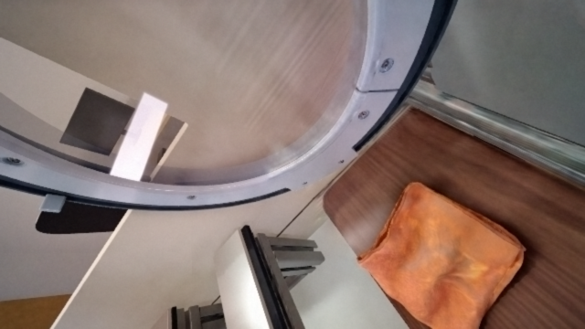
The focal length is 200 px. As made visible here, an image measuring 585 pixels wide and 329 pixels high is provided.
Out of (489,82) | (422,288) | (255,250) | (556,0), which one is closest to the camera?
(556,0)

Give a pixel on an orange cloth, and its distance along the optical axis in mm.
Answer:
[448, 262], 157 mm

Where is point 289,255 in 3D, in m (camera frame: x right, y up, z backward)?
(-0.004, -0.125, -0.274)

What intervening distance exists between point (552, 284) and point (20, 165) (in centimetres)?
33.5

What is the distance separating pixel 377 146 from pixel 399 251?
125 mm

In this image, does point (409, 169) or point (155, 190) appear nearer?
point (155, 190)

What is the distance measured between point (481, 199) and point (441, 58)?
0.420ft

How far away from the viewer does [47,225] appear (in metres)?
1.12

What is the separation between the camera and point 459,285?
159mm

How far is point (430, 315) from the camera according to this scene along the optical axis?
0.540 ft

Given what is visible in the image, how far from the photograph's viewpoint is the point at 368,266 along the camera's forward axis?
18.6cm

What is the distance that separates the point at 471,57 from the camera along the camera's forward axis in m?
0.13

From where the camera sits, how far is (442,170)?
0.666 ft

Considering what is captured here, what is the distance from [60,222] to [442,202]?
1.78 m

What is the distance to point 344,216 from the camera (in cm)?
25.4

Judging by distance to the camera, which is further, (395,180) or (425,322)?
(395,180)

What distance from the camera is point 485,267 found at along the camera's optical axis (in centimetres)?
15.3

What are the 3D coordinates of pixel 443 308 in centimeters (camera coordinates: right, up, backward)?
(12.4, -11.8, -16.3)
